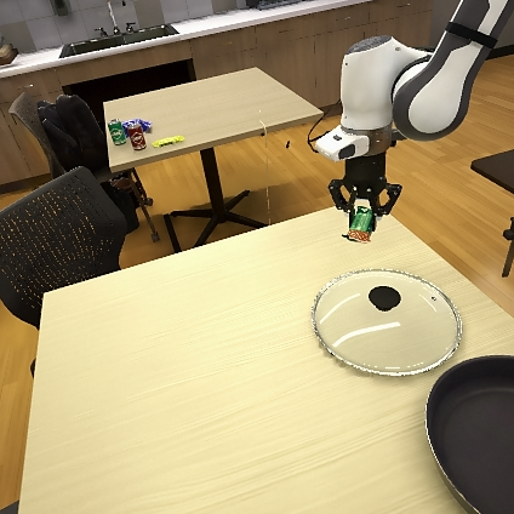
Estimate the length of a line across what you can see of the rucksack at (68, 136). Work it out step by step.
Real size ≈ 25.4 cm
Edges: (51, 145), (96, 122)
Size in the image = √((96 − 51)² + (145 − 122)²) = 51 px
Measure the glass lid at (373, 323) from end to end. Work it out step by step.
Real size ≈ 27.4 cm
Edges: (312, 323), (461, 323)
Size in the image = 461 − 312 = 149 px
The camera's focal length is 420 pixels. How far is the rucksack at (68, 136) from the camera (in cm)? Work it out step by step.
Distance from the camera = focal length × real size / size in the image = 420 × 25.4 / 51 = 209.2 cm
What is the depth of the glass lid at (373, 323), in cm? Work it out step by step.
Distance from the camera = focal length × real size / size in the image = 420 × 27.4 / 149 = 77.2 cm
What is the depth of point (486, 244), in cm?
204.5
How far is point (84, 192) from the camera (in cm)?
131.4
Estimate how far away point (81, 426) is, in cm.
74.1
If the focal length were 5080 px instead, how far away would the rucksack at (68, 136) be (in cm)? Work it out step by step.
Distance from the camera = focal length × real size / size in the image = 5080 × 25.4 / 51 = 2530.0 cm
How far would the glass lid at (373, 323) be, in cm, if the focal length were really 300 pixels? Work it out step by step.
Distance from the camera = focal length × real size / size in the image = 300 × 27.4 / 149 = 55.2 cm
